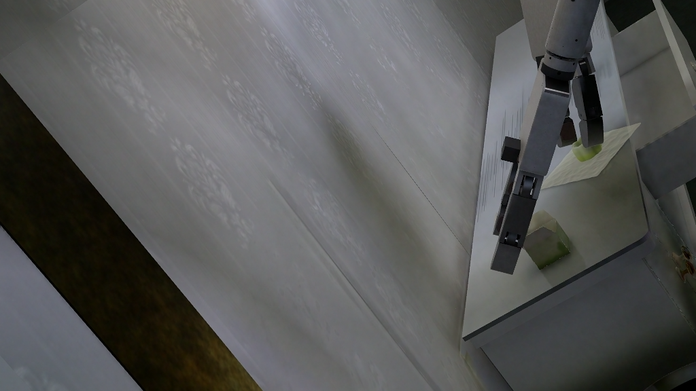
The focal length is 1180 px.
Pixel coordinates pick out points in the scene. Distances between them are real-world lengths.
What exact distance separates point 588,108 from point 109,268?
118.3 cm

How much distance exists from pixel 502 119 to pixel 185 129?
4.579 feet

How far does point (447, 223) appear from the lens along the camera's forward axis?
7.181ft

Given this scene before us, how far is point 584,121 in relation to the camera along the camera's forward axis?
2103mm

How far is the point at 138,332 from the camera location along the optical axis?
1.133 metres

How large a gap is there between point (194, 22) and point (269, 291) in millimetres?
462

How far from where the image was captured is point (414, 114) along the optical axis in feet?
7.925

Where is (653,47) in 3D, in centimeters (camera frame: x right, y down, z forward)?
(75.9, -36.7, 294.5)

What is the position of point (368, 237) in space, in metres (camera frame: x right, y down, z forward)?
(0.032, 0.064, 1.805)

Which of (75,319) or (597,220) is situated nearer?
(75,319)

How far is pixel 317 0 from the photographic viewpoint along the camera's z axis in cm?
226.5

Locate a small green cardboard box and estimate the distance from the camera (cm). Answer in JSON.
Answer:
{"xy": [541, 250], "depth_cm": 187.9}

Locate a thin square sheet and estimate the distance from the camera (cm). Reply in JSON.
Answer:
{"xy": [569, 168], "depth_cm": 218.5}

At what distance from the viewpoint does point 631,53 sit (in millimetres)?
2959

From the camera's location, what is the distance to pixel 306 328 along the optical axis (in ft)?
4.763

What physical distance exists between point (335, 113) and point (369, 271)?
1.184 feet

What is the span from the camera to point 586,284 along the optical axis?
1.806 meters

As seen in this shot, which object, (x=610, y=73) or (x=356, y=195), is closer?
(x=356, y=195)

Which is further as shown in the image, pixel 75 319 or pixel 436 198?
pixel 436 198
